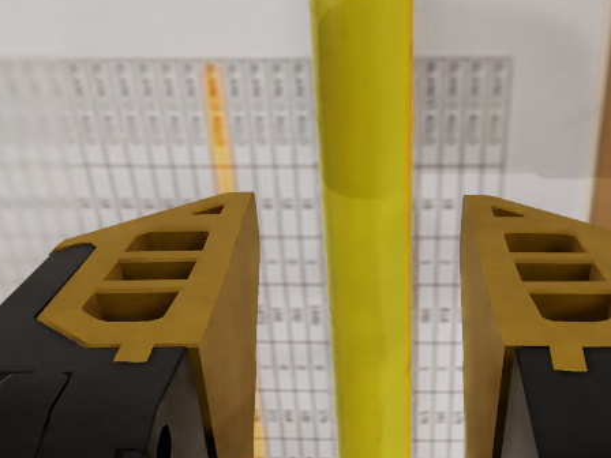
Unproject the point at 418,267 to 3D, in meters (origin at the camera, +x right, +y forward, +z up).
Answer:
(0.022, 0.193, -0.008)

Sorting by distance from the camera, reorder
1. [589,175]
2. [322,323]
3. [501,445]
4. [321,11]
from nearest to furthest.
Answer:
[501,445], [321,11], [589,175], [322,323]

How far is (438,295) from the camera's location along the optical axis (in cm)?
19.7

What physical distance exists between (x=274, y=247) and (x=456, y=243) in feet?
0.117

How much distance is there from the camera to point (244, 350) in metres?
0.148

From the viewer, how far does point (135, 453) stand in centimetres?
9.1

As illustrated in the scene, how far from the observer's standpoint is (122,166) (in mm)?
183

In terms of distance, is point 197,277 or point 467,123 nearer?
point 197,277

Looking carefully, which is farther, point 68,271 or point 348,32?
point 348,32

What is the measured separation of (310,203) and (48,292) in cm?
7.1

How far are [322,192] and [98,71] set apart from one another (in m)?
0.045

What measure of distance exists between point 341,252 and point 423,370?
4.0 centimetres

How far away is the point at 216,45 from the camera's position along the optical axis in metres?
0.166

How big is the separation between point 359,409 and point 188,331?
0.109 m

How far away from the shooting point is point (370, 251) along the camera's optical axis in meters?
0.185

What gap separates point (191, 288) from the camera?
4.84 inches

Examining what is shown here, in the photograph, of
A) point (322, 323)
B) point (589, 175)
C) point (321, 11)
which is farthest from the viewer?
point (322, 323)

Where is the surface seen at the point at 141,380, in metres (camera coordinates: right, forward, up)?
(-0.016, 0.100, -0.015)

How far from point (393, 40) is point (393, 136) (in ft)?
0.062

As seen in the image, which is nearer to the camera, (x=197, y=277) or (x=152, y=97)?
(x=197, y=277)

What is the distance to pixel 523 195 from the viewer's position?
0.180 meters

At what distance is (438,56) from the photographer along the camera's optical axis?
6.43 inches

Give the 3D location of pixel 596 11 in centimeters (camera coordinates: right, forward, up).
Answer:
(4.8, 15.6, 3.6)
